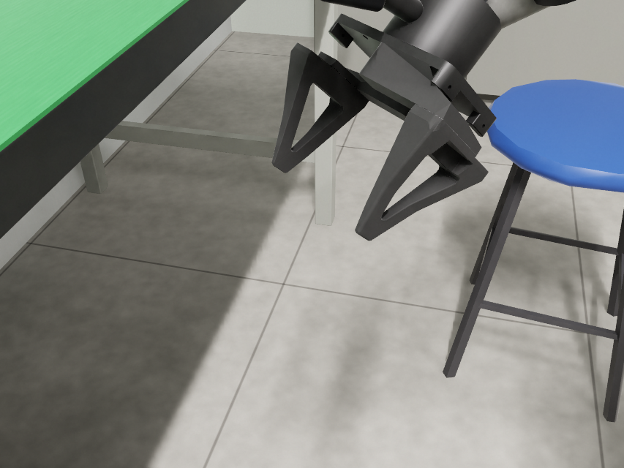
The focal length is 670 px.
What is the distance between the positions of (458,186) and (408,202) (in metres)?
0.030

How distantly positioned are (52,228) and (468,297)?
3.147 ft

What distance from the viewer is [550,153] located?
0.902 m

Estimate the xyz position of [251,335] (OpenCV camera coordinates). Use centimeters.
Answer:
(-11.6, 19.4, 127.2)

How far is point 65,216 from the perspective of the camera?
5.239 feet

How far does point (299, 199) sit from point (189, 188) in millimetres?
288

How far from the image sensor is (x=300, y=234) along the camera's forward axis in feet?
5.020

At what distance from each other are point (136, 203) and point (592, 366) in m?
1.077

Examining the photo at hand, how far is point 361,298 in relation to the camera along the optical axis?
135.3cm

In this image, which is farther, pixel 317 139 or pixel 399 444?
pixel 399 444

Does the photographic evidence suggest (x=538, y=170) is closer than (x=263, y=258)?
Yes

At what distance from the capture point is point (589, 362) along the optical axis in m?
1.213

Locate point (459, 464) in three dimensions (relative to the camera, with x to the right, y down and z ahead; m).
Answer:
(0.230, 0.360, 1.044)

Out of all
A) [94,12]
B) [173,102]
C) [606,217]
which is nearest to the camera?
[94,12]

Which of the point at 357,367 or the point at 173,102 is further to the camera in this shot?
the point at 173,102

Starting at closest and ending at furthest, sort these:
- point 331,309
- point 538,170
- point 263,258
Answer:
point 538,170, point 331,309, point 263,258

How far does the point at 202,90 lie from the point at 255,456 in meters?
1.405

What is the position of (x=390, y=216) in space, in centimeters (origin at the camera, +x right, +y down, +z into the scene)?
(4.5, -1.0, 38.2)

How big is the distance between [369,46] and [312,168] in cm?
135.1

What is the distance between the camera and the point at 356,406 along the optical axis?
1136 millimetres

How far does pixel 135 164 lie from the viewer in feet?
5.865

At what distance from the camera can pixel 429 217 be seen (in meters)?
1.580

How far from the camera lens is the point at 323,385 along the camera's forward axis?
1.173 meters
